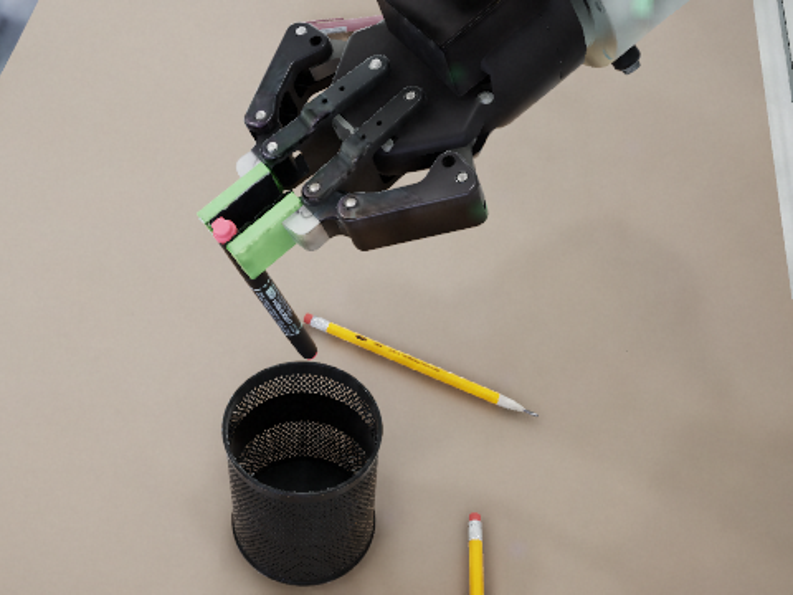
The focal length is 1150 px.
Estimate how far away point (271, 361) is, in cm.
74.4
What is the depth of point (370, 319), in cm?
76.3
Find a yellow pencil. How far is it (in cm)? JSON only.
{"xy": [463, 382], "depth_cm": 71.9}
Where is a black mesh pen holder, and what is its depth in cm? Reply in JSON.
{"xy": [309, 519], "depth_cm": 58.8}
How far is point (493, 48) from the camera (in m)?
0.473
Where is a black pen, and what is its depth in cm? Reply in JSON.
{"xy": [286, 316], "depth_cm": 55.9}
